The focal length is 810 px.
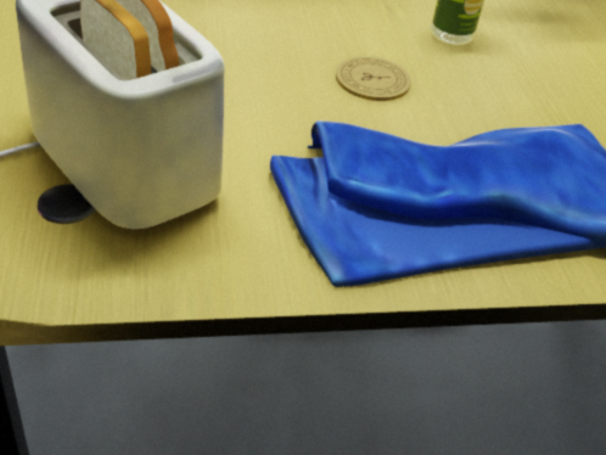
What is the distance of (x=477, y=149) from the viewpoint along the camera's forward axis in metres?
0.876

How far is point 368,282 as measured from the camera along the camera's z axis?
775mm

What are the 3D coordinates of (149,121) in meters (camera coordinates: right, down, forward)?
(-0.134, -0.093, 0.705)

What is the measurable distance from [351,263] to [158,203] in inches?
7.61

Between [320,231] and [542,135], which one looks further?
[542,135]

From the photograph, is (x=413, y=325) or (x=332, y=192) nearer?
(x=413, y=325)

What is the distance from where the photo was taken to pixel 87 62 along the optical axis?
0.711 metres

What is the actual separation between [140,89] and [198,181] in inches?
5.11

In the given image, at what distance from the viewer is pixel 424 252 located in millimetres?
801

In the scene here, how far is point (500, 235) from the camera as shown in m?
0.829

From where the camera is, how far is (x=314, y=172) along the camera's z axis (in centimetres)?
87.1

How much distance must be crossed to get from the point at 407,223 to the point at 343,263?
0.093 meters

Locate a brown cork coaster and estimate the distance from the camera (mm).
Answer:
(380, 77), 1048 mm

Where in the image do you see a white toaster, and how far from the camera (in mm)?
[74, 111], 741 mm

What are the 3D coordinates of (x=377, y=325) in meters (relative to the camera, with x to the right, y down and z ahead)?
(0.071, 0.093, 0.764)

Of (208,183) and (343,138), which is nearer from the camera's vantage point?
(208,183)

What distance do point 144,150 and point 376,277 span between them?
0.249 meters

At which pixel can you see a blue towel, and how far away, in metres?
(417, 220), 0.834 metres

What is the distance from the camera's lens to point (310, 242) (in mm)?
793

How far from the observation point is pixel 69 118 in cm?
75.7
